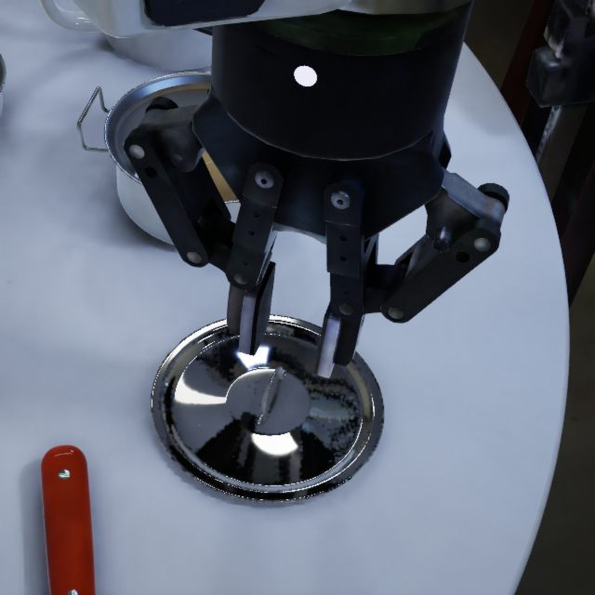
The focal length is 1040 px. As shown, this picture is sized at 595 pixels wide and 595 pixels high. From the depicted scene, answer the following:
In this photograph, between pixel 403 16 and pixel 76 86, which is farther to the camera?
pixel 76 86

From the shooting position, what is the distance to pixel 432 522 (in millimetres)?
412

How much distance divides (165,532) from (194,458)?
0.034 m

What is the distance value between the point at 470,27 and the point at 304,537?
179.4cm

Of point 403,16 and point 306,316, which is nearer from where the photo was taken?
point 403,16

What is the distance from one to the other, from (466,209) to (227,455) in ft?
0.497

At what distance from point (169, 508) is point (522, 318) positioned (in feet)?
0.639

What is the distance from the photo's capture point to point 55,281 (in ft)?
1.573

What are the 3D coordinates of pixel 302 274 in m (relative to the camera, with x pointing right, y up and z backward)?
(0.002, 0.011, -0.499)

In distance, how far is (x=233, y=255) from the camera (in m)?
0.375

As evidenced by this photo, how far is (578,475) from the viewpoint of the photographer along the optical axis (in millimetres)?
1338

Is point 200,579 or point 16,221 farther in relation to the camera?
point 16,221

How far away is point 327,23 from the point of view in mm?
270

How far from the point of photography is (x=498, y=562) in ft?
1.322

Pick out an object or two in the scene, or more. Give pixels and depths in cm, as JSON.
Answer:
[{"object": "fork", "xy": [74, 482], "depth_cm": 39.3}]

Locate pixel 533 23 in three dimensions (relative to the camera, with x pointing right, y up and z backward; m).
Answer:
(0.356, 0.414, -1.567)

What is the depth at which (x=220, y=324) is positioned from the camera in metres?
0.466

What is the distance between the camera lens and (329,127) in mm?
292
